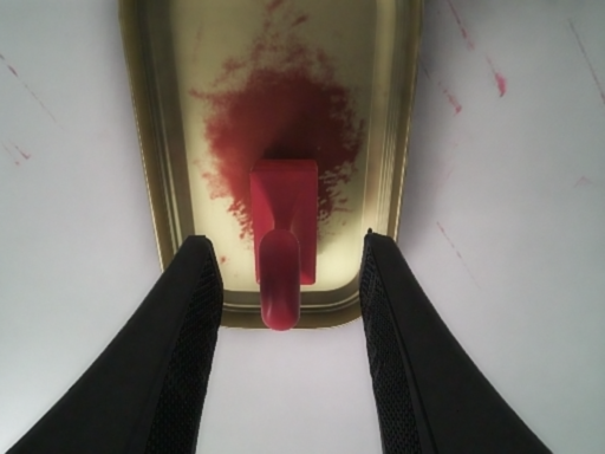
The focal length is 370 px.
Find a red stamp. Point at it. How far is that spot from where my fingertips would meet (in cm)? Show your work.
Where the fingertips would meet: at (291, 263), depth ≈ 9.4 cm
Red stamp: at (275, 232), depth ≈ 8.6 cm
Forward = object depth - fingertip depth = 8.6 - 9.4 = -0.8 cm
Right of the fingertips ≈ -0.3 cm
Down from the fingertips ≈ -0.8 cm
Straight-line distance = √(forward² + right² + down²) = √((-0.8)² + (-0.3)² + (-0.8)²) = 1.2 cm
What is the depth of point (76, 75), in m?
0.120
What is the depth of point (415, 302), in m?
0.070
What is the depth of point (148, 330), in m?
0.065
